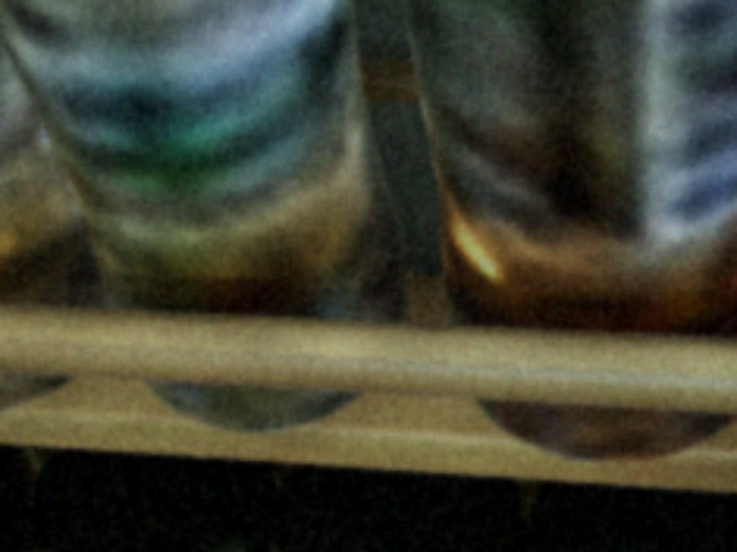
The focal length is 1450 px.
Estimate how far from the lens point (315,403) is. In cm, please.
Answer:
20.6 cm
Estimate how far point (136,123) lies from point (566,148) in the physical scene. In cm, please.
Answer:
4.9 cm
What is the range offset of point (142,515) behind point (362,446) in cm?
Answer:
5.5 cm
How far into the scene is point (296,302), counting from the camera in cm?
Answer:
19.2 cm
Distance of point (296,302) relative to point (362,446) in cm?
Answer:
3.1 cm
